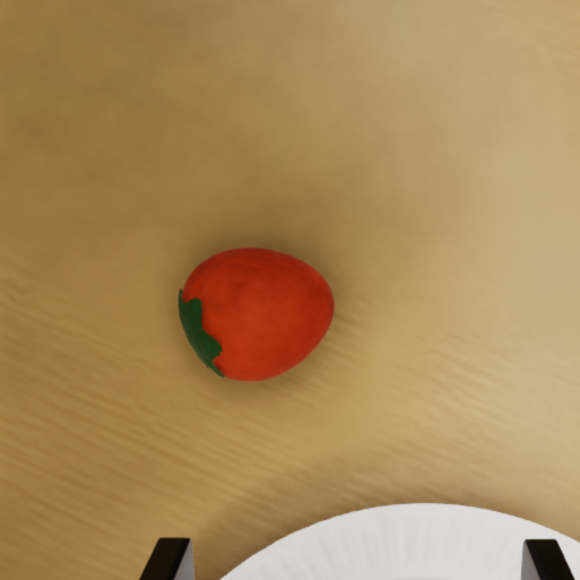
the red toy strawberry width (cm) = 4.5
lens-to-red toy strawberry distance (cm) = 21.5
